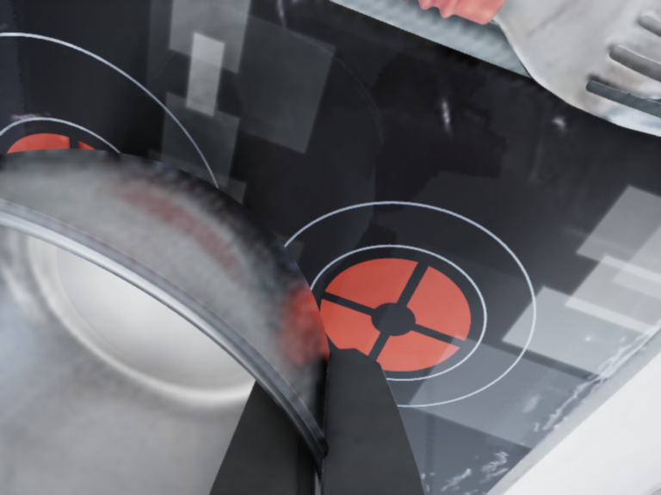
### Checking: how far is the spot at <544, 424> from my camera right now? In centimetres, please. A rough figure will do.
17 centimetres

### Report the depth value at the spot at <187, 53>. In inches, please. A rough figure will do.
5 inches

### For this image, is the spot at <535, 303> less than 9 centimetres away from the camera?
no

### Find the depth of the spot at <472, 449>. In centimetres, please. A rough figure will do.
19 centimetres

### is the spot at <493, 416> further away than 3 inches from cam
yes

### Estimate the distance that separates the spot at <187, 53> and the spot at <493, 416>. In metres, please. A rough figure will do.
0.16 metres

